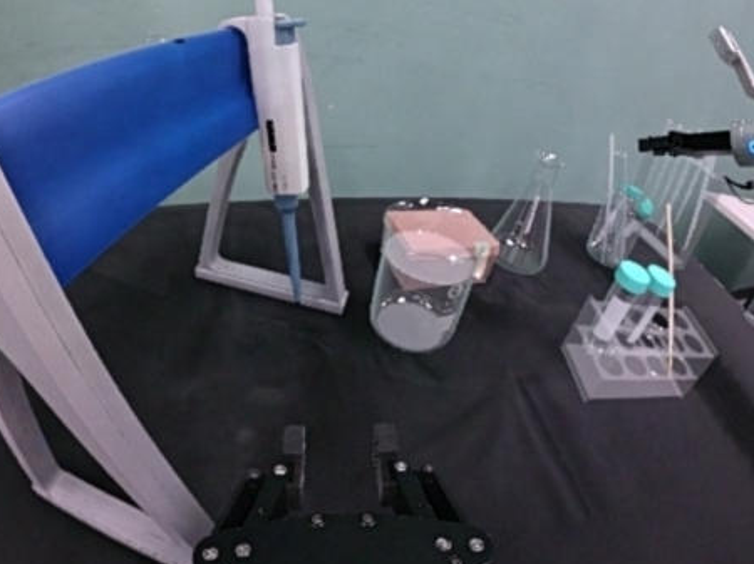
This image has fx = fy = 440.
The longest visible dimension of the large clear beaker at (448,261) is 14 centimetres.
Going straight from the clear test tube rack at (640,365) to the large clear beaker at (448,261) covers 29 centimetres.
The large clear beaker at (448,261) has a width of 8 centimetres.
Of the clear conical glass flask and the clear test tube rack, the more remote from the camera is the clear conical glass flask.
